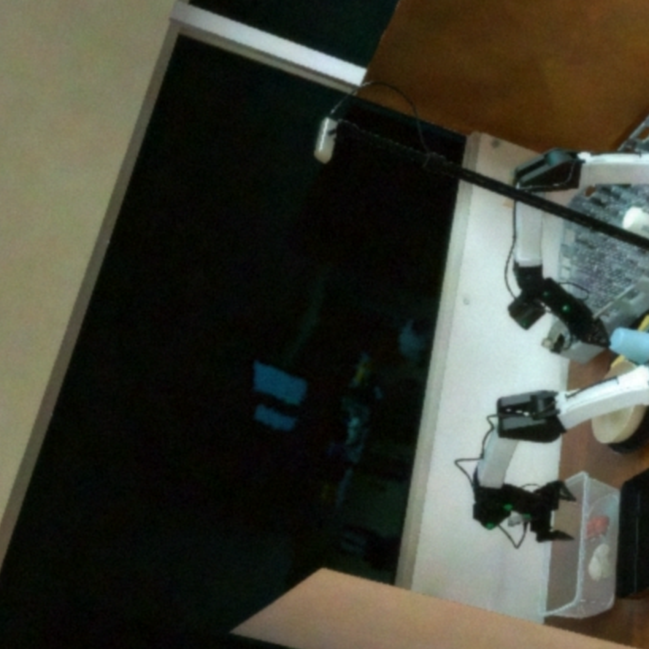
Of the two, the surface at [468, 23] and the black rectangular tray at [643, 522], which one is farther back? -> the surface at [468, 23]
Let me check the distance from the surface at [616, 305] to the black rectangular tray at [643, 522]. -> 0.54 metres
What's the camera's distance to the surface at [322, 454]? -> 2.45 metres
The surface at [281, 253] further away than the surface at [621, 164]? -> yes
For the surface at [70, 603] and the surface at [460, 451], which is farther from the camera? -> the surface at [460, 451]
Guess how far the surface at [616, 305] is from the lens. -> 2.32 metres
